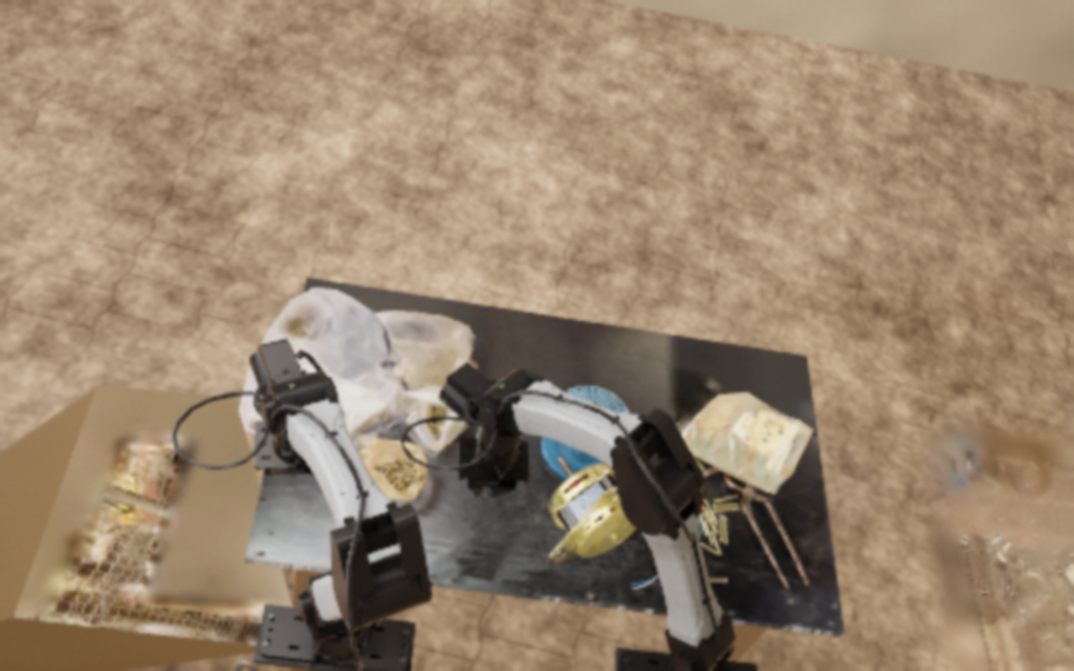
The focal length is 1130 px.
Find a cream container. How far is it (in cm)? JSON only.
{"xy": [762, 435], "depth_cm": 177.4}
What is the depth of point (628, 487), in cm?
135.6
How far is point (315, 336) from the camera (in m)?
1.76
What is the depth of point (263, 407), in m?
1.31
